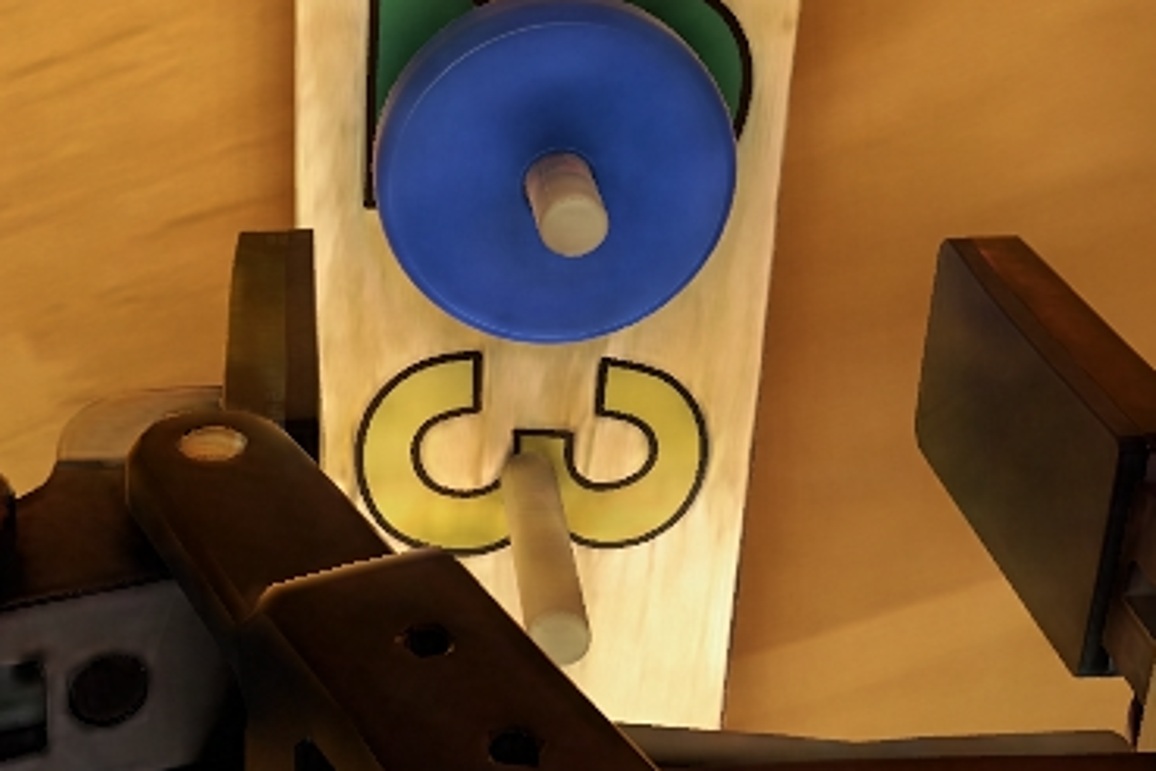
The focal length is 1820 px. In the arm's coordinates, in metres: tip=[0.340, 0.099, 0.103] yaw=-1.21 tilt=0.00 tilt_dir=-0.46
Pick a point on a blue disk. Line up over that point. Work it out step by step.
Blue disk: at (440, 145)
Where the gripper would land: (576, 227)
Offset right in the picture ~ -0.014 m
Offset up in the picture ~ 0.010 m
Picture right, in the arm's axes = (cos(yaw), sin(yaw)) = (cos(-1.21), sin(-1.21)) = (0.353, -0.936)
Picture up, in the arm's axes = (-sin(yaw), cos(yaw)) = (0.936, 0.353)
Move = offset right * picture right + offset up * picture up = -0.014 * (0.353, -0.936) + 0.010 * (0.936, 0.353) = (0.004, 0.017) m
Goal = tip + move = (0.340, 0.099) + (0.004, 0.017) = (0.344, 0.116) m
Distance to move = sqrt(0.004**2 + 0.017**2) = 0.017 m
Lined up before moving (within 0.02 m)? 0.017 < 0.02, so yes
